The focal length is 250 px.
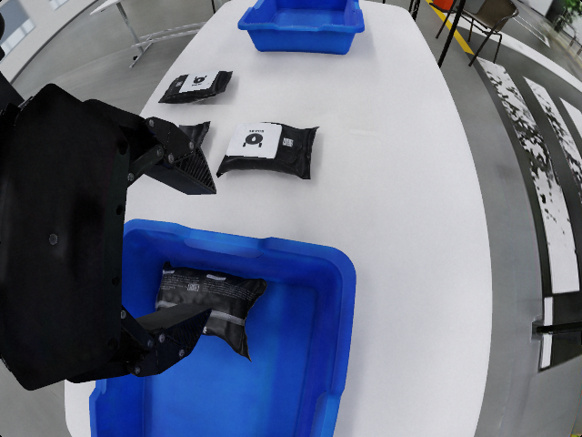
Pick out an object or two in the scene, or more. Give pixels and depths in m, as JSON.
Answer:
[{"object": "black package", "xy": [246, 139], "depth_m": 0.298}, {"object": "desk", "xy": [457, 15], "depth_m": 1.006}]

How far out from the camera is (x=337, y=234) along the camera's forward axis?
28.5 centimetres

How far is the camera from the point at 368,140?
1.092 feet

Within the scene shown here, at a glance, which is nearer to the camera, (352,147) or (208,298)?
(208,298)

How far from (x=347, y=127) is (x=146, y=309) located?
1.184ft

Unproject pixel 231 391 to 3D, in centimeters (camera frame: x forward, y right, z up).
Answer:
(22.2, -6.5, -18.7)

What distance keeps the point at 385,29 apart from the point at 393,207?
503 millimetres

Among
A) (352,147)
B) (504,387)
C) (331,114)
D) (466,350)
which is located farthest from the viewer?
(504,387)

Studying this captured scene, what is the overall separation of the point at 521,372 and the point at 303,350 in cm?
144.7

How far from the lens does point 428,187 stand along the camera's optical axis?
0.30 m

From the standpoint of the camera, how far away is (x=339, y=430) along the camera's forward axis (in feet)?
0.66

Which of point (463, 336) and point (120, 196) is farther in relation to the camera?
point (463, 336)

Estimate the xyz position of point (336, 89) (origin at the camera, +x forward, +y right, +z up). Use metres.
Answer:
(0.376, 0.077, 0.216)

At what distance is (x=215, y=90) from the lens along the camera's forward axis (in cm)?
35.3

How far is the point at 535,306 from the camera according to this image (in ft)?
2.75

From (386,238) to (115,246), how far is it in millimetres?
272

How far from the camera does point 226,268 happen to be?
25.7 centimetres

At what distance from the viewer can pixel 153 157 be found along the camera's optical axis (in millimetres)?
104
